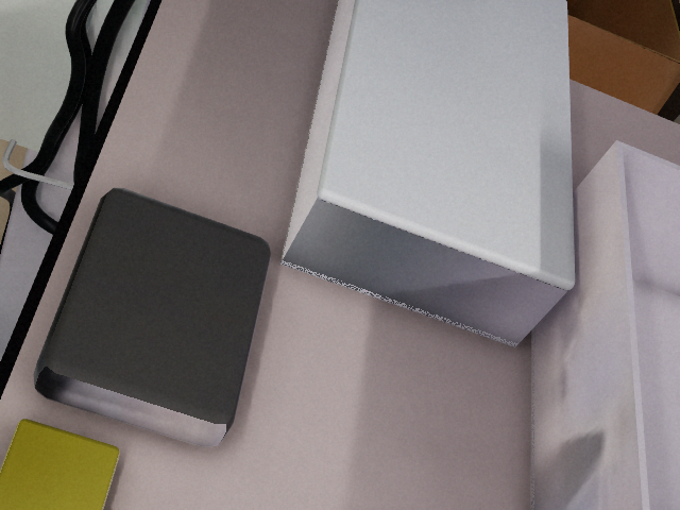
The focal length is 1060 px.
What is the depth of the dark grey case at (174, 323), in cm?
37.5
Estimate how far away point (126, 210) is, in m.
0.402
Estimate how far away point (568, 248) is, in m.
0.440
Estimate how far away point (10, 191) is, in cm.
65.9
